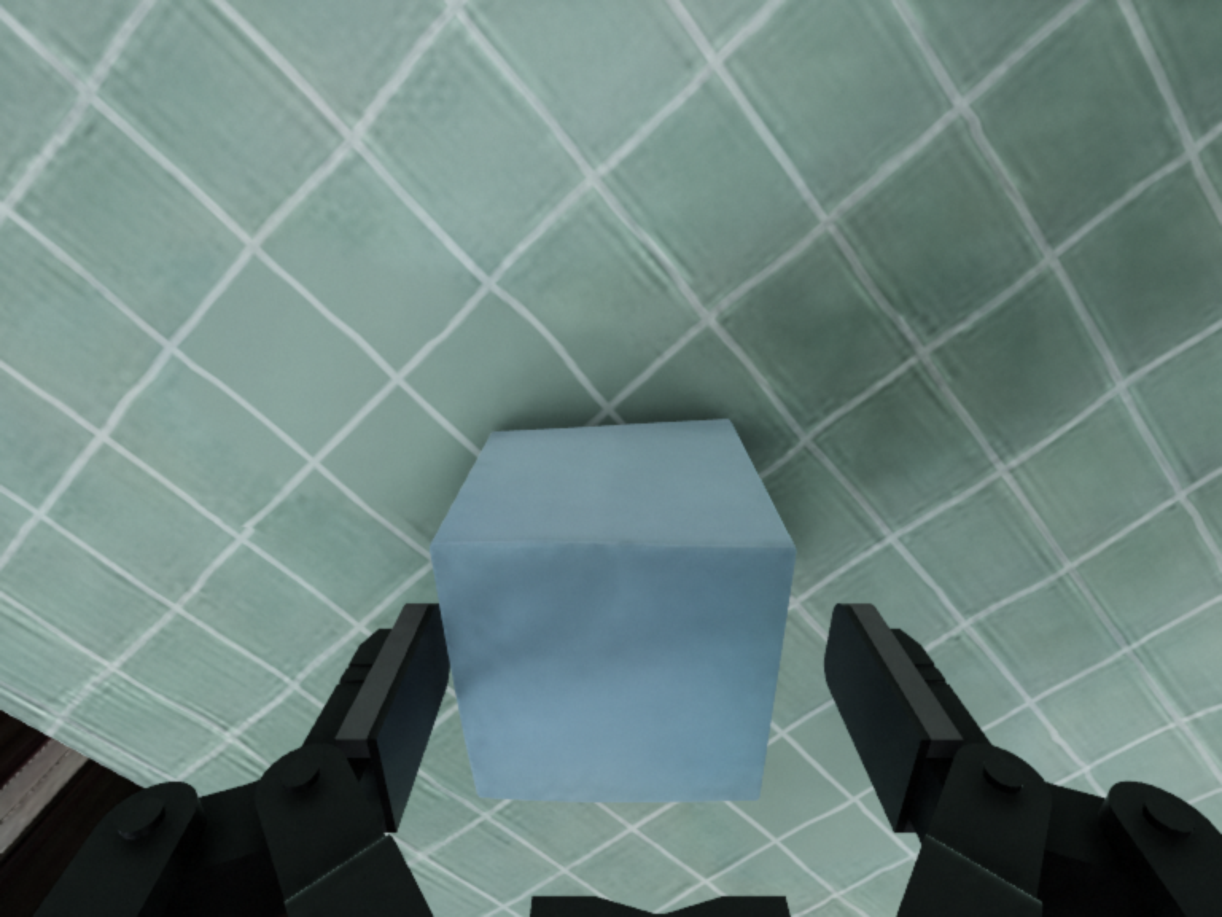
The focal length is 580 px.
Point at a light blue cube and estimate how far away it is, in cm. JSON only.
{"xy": [584, 588], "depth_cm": 11.3}
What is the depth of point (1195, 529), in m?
0.188
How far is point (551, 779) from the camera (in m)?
0.133
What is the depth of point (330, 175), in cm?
14.6
